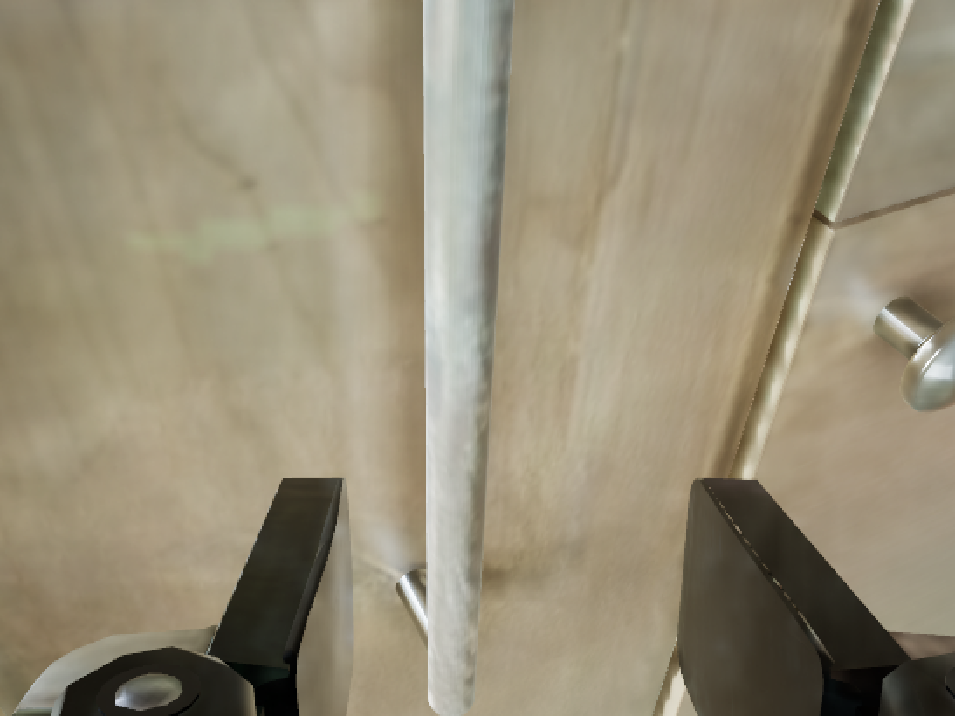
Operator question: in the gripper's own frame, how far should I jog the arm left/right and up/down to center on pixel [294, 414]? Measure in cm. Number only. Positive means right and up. [-3.7, -1.2]
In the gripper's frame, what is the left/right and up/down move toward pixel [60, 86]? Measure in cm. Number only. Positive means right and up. [-6.0, 4.8]
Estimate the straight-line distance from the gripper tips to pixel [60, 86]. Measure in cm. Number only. 9.0
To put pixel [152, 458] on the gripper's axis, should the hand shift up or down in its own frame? down
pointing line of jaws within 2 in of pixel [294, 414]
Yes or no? Yes
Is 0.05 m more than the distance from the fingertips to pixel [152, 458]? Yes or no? No
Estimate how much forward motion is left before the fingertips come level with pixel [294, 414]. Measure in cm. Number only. 9.2
